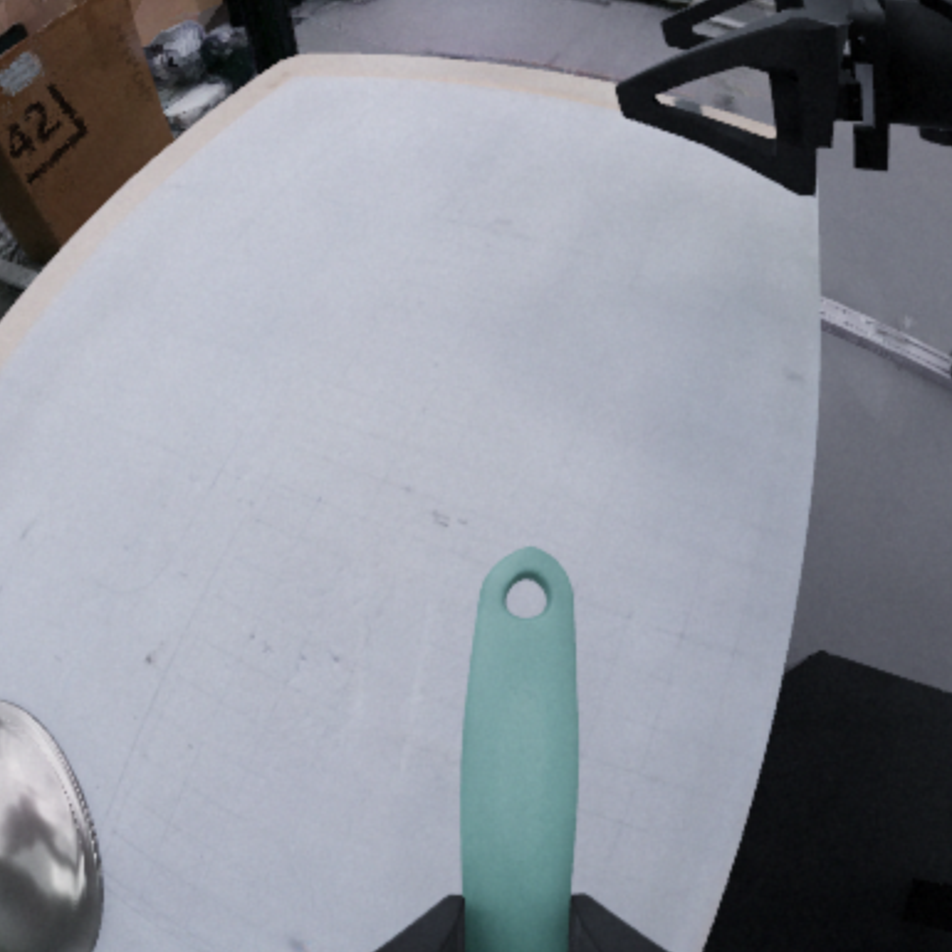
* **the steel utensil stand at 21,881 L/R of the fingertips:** left
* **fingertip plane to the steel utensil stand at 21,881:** 8.5 cm
